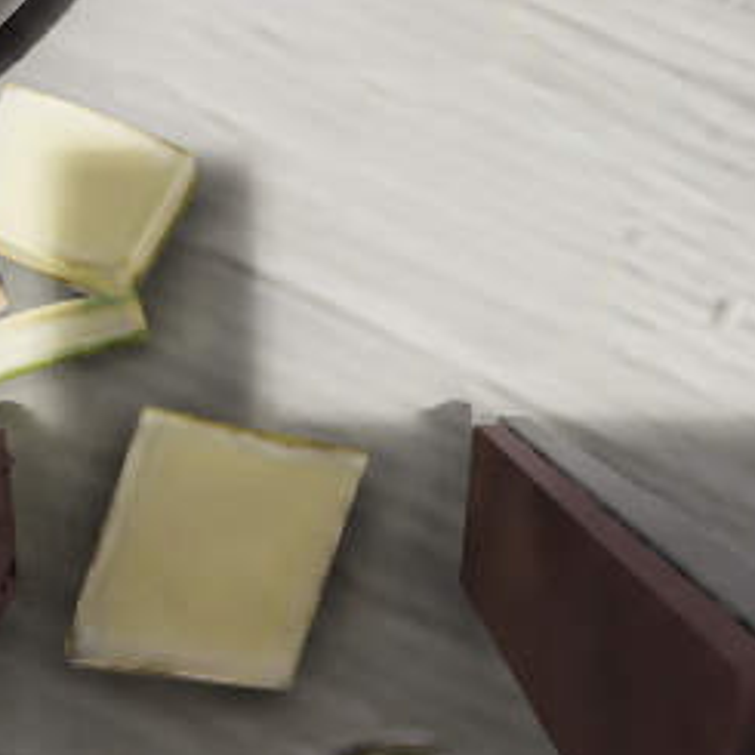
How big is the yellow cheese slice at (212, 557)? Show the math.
Real span ≈ 3.2 cm
Opposite edges: (173, 677), (256, 428)
Span in pixels = sqrt((256 - 173)^2 + (677 - 428)^2) = 262 px
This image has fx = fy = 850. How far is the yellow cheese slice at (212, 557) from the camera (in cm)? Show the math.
Distance = focal length * real span / span in pixels = 850 * 3.2 / 262 = 10.4 cm
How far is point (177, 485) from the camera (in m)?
0.104
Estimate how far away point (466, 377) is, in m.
0.117
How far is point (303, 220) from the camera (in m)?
0.122
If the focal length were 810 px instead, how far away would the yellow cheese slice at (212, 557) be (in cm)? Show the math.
Distance = focal length * real span / span in pixels = 810 * 3.2 / 262 = 9.9 cm
